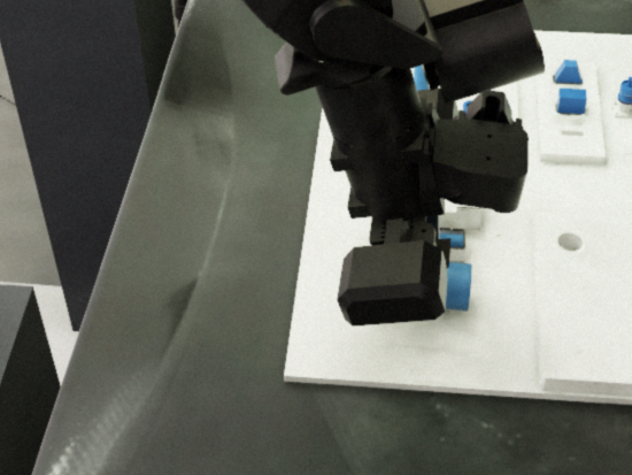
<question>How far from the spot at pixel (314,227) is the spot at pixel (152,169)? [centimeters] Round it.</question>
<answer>15 cm.</answer>
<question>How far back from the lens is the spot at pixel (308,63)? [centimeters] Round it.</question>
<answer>68 cm.</answer>
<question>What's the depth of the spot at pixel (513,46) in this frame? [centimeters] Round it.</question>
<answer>67 cm.</answer>
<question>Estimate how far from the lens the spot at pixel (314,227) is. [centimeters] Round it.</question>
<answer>89 cm.</answer>
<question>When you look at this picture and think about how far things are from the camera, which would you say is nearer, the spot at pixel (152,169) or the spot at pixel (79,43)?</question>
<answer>The spot at pixel (152,169).</answer>
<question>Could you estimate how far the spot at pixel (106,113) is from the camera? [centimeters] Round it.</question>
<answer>123 cm.</answer>
